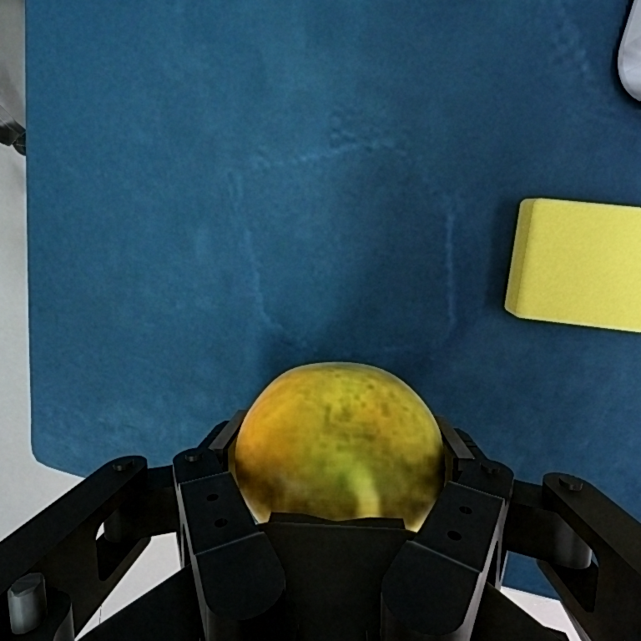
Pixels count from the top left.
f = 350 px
Q: Depth to the spot at pixel (277, 46), please. In cm, please.
A: 16.3 centimeters
Q: In terms of depth, which comes first from the camera: the spot at pixel (223, 296) or the spot at pixel (634, 530)?
A: The spot at pixel (634, 530)
Q: Guess how far the spot at pixel (252, 421) is from the lens. In cm, please.
A: 11.1 centimeters
Q: What's the depth of the spot at pixel (242, 37) in this frame, in cm?
A: 16.3 centimeters
